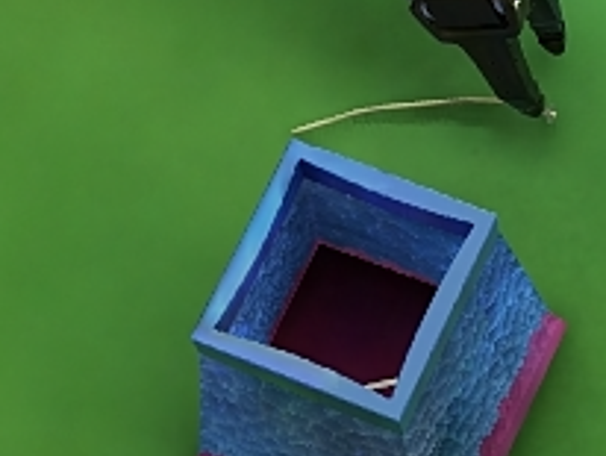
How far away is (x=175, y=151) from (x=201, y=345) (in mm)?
221

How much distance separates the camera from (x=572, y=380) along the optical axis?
46.38 inches

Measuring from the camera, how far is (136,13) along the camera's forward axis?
1.277m

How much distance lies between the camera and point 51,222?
1246mm

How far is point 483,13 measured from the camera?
1.131 m

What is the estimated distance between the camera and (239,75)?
126.1 cm

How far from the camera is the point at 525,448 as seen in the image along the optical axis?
117.0 cm

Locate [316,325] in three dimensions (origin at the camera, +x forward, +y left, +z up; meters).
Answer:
(1.204, -0.006, -0.043)

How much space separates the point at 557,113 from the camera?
4.031ft

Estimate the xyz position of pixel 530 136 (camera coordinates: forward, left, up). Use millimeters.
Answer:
(1226, -103, 41)

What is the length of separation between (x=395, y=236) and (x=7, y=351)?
0.206m

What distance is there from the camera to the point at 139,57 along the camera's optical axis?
1.270 m

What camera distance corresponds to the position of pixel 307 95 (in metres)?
1.253

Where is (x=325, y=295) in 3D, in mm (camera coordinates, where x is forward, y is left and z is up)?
(1209, -10, -30)
